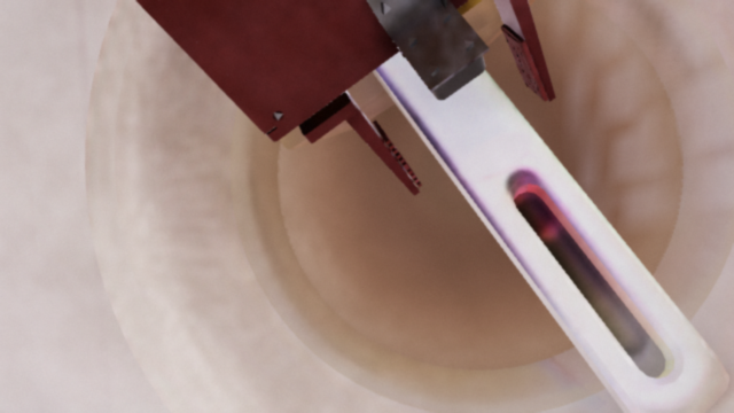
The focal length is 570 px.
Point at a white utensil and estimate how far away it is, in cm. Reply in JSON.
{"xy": [588, 265], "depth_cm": 29.5}
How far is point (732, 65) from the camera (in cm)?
30.8
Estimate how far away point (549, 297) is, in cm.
28.0
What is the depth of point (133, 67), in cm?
29.0
